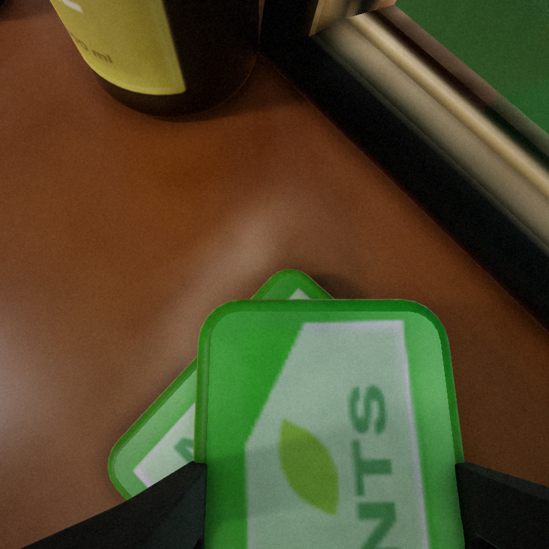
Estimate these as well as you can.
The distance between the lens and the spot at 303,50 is 14.9 cm.
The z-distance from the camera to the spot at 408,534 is 7.3 cm.
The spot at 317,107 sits 15.9 cm from the camera.
